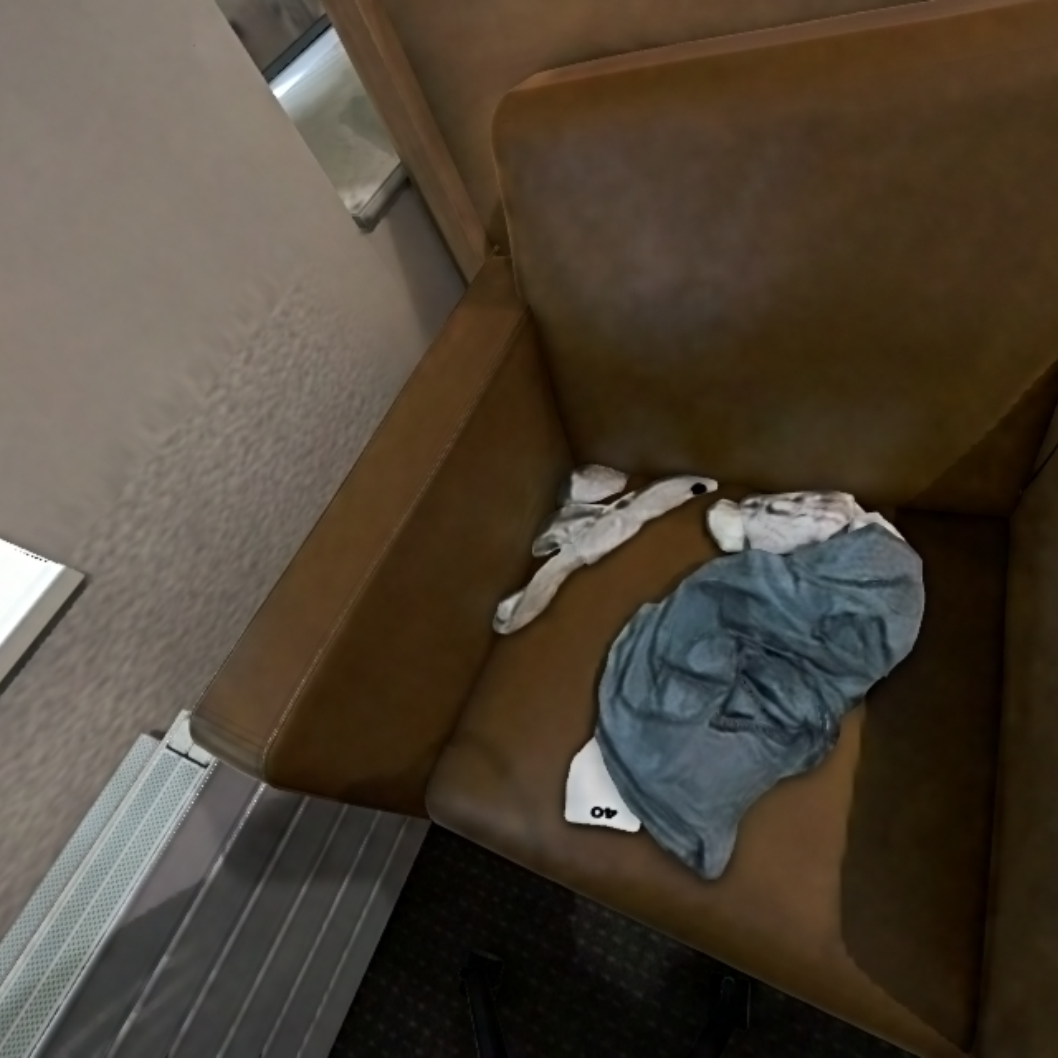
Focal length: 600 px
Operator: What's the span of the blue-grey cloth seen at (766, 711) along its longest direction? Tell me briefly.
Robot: My estimate is 366 mm.
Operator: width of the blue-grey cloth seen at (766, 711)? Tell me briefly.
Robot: Somewhere near 223 mm.
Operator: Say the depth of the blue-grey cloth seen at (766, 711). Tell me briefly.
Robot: About 606 mm.
